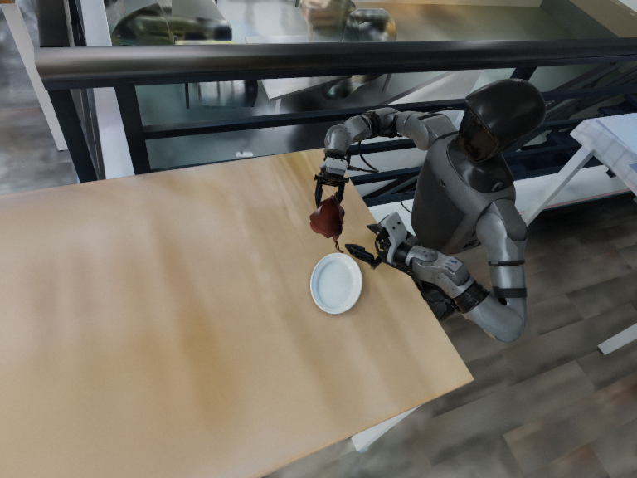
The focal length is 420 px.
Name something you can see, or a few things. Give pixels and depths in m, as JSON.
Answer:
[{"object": "white plate", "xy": [331, 286], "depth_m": 1.032}, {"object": "dark metal railing", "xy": [65, 67], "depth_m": 0.958}]

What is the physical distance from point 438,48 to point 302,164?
0.572 meters

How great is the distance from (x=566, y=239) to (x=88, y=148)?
2.433 metres

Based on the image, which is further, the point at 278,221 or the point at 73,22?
the point at 73,22

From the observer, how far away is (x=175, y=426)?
786 mm

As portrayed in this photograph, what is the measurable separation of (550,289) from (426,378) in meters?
1.562

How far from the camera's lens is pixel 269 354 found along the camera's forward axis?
2.967 ft

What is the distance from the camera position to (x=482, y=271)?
2.160 meters

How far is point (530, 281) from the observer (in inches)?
85.84

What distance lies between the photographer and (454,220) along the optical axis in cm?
89.9

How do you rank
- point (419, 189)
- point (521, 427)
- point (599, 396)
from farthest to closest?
point (599, 396) > point (521, 427) > point (419, 189)

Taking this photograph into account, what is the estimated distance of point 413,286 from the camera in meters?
1.087

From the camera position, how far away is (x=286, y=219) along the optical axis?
1141 mm

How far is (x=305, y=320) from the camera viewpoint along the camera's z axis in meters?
0.969

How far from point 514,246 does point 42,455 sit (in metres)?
0.925

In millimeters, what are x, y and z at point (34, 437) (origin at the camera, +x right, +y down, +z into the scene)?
(-494, 346, 733)

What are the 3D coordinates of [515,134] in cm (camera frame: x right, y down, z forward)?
(34.1, -18.2, 72.9)

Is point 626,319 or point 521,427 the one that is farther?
point 626,319
